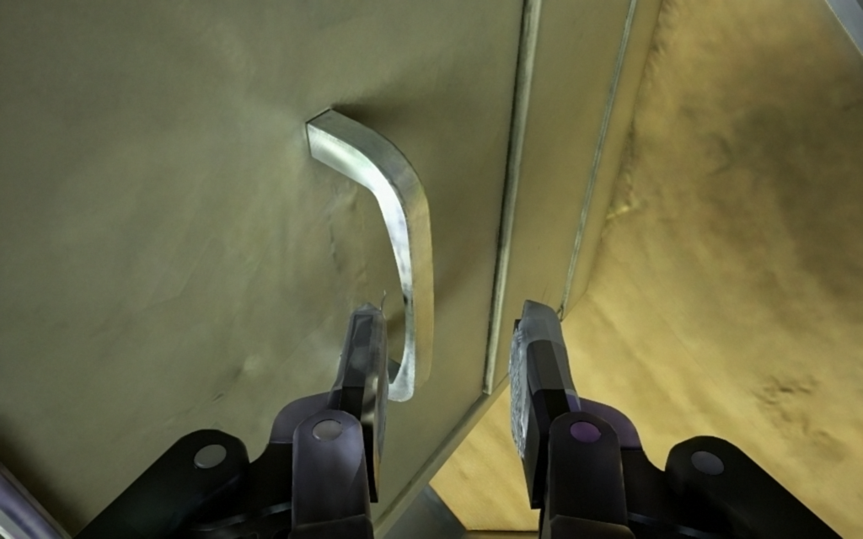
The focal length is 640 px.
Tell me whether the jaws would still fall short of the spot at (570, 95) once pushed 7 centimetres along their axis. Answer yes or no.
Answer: Yes.
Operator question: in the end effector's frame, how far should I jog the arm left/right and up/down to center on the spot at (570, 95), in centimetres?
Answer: 5.3 centimetres right / 2.3 centimetres up.
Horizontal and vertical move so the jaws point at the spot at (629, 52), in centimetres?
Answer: 8.8 centimetres right / 3.1 centimetres up.
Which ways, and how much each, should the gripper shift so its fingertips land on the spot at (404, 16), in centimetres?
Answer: 1.0 centimetres left / 6.7 centimetres up / 4.4 centimetres forward.
